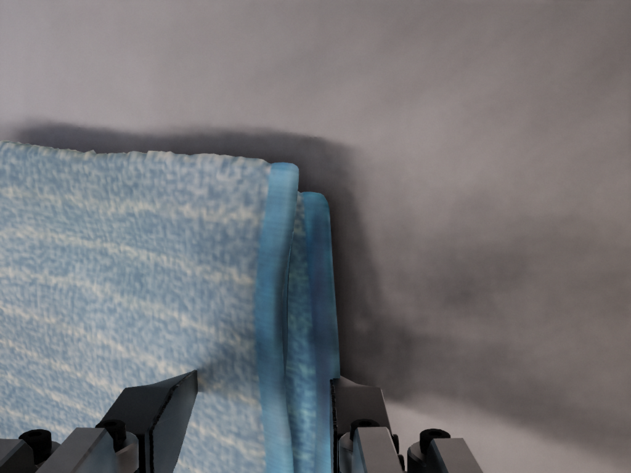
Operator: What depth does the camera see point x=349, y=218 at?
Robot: 7.4 inches
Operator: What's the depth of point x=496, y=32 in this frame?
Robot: 6.2 inches
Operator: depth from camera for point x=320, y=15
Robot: 7.1 inches
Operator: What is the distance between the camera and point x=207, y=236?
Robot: 7.3 inches
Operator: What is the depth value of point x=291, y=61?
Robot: 7.4 inches
